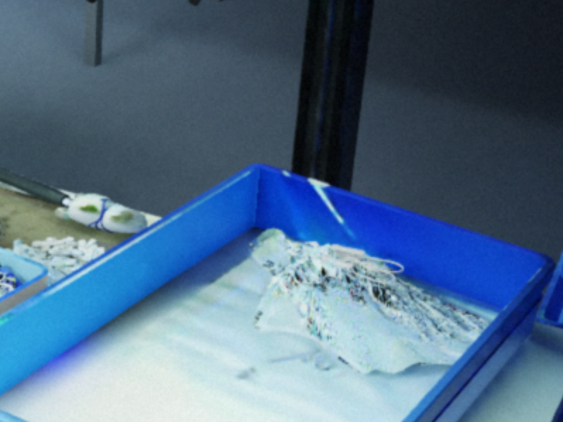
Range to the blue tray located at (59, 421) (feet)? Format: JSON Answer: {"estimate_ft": 4.3}
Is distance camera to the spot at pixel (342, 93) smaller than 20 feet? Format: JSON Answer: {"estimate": true}
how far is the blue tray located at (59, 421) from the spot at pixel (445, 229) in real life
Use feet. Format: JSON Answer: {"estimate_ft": 1.7}
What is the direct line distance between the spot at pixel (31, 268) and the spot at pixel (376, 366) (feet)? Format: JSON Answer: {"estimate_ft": 1.2}
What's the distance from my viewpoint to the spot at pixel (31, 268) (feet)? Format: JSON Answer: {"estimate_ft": 4.8}
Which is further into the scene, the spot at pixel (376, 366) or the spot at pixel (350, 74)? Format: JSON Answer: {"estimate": "spot at pixel (350, 74)"}
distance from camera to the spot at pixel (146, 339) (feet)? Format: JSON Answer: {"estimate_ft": 4.8}
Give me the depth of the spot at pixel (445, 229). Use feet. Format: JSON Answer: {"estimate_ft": 5.2}
